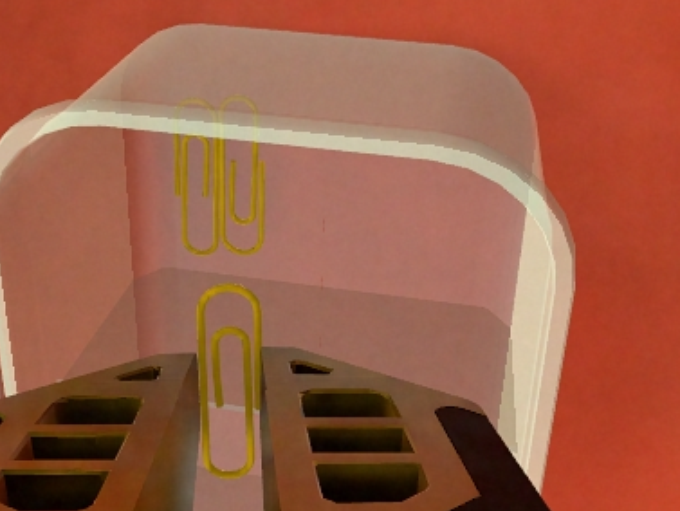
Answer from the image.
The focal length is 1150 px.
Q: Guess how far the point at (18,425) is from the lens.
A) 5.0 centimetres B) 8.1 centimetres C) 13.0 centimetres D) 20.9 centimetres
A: C)
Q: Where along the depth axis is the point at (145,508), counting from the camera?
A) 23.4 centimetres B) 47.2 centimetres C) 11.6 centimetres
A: C)
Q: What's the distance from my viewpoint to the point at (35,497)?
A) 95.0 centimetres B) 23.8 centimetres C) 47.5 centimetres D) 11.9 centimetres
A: D)
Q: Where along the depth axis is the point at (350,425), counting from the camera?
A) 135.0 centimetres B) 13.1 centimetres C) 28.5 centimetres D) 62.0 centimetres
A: B)
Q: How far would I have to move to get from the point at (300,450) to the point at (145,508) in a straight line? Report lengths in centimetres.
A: 1.7 centimetres
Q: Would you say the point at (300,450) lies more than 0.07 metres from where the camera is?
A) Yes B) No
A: A)
